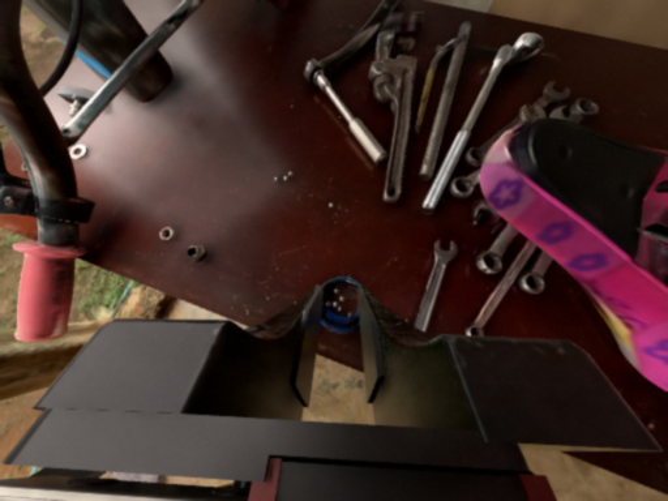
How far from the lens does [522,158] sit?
9.3 cm

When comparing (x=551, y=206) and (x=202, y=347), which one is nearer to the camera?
(x=202, y=347)

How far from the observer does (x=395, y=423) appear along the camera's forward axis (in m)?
0.061

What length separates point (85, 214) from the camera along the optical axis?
0.179 m

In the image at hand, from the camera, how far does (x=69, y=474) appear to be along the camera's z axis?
281 millimetres

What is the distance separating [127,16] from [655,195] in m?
0.425

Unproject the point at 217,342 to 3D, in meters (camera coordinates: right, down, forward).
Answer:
(-0.017, 0.013, 0.030)

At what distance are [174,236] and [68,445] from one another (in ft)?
0.690

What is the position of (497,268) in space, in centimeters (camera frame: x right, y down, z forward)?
(13.6, 1.5, 17.3)

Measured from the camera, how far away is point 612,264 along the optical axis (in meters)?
0.096

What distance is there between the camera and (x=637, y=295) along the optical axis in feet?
0.328

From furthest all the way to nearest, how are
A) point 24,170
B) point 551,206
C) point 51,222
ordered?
1. point 24,170
2. point 51,222
3. point 551,206

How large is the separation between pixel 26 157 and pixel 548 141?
31.1 cm

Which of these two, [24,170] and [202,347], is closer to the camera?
[202,347]

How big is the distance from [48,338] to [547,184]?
36.7 cm

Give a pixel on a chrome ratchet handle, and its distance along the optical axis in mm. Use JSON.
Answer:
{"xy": [452, 163], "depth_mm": 189}

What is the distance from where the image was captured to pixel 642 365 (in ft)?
0.427

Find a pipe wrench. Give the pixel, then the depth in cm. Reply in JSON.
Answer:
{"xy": [392, 76], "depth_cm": 20.6}

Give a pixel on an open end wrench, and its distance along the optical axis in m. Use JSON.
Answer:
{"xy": [440, 256], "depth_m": 0.179}

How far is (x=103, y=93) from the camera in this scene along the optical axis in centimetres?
16.7
